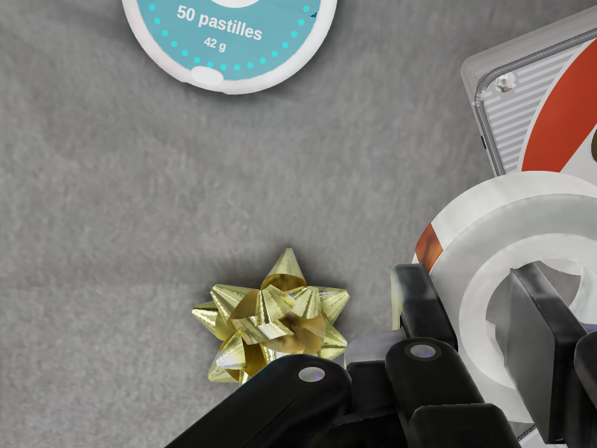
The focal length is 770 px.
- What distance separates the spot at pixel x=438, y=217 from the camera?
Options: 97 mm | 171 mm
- 171 mm
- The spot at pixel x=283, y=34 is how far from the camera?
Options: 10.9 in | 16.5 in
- 10.9 in
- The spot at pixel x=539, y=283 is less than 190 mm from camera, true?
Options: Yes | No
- Yes
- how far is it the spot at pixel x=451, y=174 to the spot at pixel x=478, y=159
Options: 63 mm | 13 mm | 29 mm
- 13 mm
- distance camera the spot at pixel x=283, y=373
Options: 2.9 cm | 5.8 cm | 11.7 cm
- 11.7 cm
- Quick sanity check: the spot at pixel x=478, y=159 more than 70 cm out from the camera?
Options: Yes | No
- No
